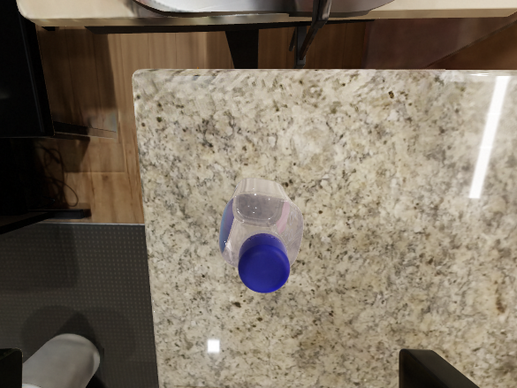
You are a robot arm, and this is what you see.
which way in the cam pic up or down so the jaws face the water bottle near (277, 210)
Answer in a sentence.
From the wrist cam's viewpoint, getting the tool on the water bottle near (277, 210) means going up.

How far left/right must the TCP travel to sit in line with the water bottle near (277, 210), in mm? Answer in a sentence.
The horizontal offset in the image from the tool tip to the water bottle near (277, 210) is 30 millimetres to the right.

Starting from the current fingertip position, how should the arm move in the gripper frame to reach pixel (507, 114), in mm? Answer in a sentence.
For the jaws to reach pixel (507, 114), they need to travel 322 millimetres to the right, 152 millimetres up and 197 millimetres forward.

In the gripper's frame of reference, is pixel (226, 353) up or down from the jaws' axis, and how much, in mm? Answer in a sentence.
The gripper's vertical error to pixel (226, 353), expressed in its own frame, is 192 millimetres down.

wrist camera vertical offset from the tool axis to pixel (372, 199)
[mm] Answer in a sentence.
Looking through the wrist camera, the vertical separation between the gripper's forward line and pixel (372, 199) is 51 millimetres up.

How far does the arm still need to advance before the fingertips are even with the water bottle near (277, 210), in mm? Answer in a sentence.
Depth-wise, along the approach, the water bottle near (277, 210) lies in front of the fingers by 93 millimetres.

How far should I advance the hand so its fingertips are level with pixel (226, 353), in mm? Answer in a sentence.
The approach depth from the fingertips to pixel (226, 353) is about 292 millimetres.

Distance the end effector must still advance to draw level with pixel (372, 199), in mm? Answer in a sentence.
Ignoring sideways offset, pixel (372, 199) is ahead of the fingertips along the tool axis by 227 millimetres.

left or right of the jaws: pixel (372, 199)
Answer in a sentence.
Relative to my fingers, pixel (372, 199) is on my right.

